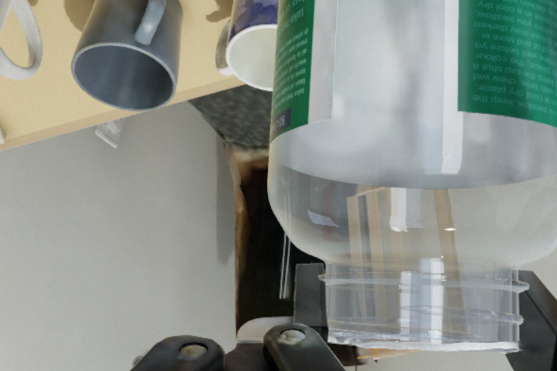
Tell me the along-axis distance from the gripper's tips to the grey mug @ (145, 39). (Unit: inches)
approximately 15.0 in
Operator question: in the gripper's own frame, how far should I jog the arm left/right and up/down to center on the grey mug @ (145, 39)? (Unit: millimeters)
left 158 mm, then up 50 mm
